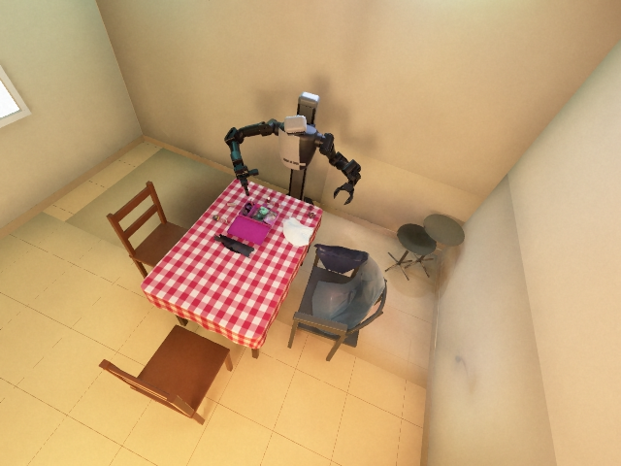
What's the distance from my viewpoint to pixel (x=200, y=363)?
1.85 m

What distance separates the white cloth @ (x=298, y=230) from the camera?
2.23 m

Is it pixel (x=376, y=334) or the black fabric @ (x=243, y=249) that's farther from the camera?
Pixel (x=376, y=334)

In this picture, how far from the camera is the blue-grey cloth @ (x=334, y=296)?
2.28 m

